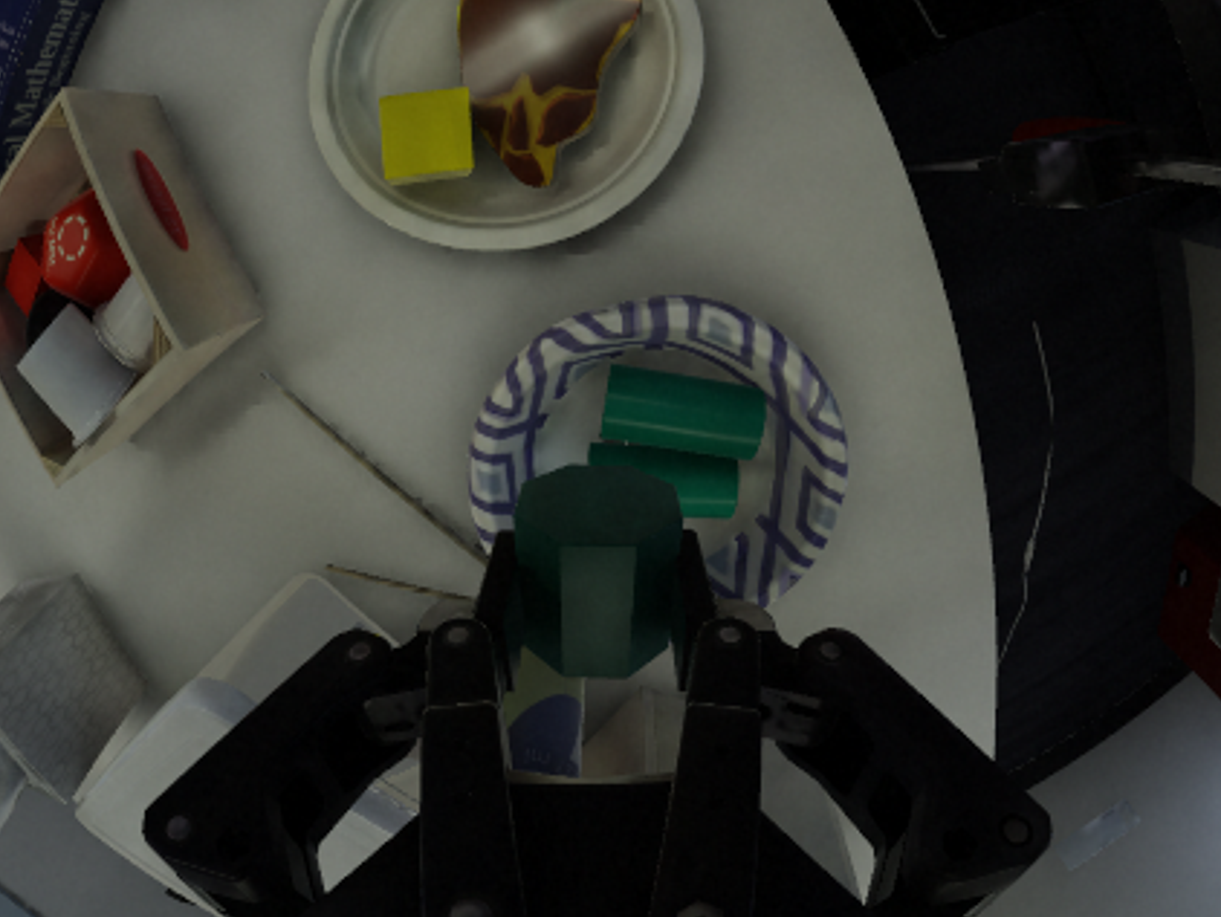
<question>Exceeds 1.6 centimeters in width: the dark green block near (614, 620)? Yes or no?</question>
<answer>yes</answer>
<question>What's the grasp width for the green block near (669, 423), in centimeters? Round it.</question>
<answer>3 centimeters</answer>
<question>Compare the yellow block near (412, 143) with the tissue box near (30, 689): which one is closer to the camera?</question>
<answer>the yellow block</answer>
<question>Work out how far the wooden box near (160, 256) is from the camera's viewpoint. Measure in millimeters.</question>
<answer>162 millimeters</answer>
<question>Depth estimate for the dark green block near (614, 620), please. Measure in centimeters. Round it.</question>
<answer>13 centimeters</answer>
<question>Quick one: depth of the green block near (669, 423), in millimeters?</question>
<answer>208 millimeters</answer>
